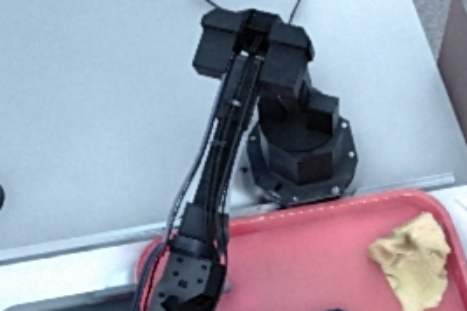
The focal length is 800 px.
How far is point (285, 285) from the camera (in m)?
1.02
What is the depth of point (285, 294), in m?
1.01
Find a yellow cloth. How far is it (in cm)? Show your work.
Location: (415, 276)
Opposite edges: (397, 227), (440, 300)
Apparent size = √((440 − 397)² + (300 − 227)²) = 85 px
Real size ≈ 10.6 cm
Distance from the camera = focal length × real size ÷ apparent size = 800 × 10.6 ÷ 85 = 99.8 cm
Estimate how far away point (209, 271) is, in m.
0.70
